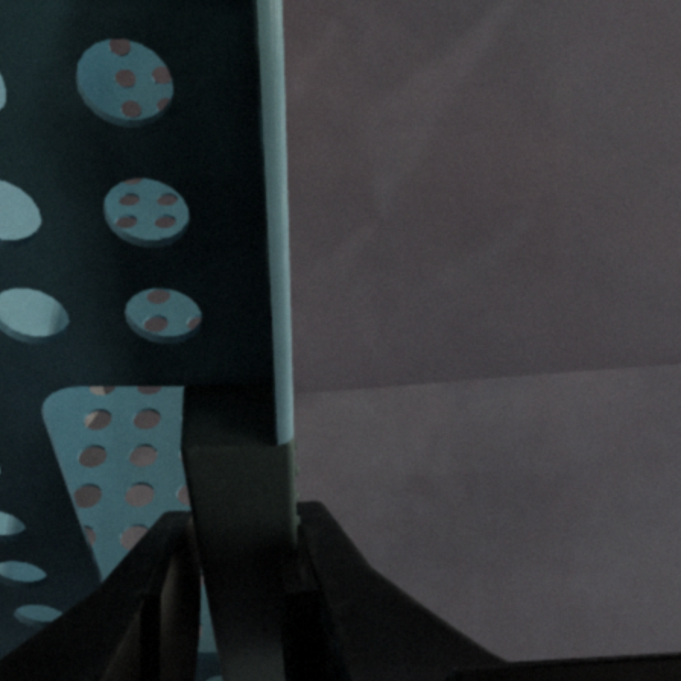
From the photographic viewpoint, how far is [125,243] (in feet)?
0.30

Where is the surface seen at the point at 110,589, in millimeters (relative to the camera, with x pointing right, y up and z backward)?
(-28, -30, -103)

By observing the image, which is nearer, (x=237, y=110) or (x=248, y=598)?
(x=237, y=110)

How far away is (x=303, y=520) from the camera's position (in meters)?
0.13

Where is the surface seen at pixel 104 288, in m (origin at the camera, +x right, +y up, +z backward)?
(-0.027, 0.006, -0.097)

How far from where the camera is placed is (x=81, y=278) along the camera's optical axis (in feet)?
0.32

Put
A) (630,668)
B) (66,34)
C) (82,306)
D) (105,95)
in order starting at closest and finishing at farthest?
(630,668) < (66,34) < (82,306) < (105,95)

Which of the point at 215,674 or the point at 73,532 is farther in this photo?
the point at 215,674

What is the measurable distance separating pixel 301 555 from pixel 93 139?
6.2 cm

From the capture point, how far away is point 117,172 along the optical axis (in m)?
0.09

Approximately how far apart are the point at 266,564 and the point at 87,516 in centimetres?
14.7

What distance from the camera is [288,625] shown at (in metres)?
0.10

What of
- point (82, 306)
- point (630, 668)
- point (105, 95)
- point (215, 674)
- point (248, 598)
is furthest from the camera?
point (105, 95)

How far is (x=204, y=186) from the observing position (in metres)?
0.09

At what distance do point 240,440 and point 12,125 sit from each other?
4.3cm

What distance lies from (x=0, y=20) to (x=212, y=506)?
6.2 centimetres

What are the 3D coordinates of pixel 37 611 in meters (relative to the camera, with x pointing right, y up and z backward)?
(-0.082, -0.073, -0.230)

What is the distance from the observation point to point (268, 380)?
109 mm

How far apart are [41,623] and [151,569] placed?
6.1 centimetres

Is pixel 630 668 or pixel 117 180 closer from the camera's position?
pixel 630 668

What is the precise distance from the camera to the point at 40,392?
4.30 inches

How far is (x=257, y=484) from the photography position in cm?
10.8

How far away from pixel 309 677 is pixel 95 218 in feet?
0.19
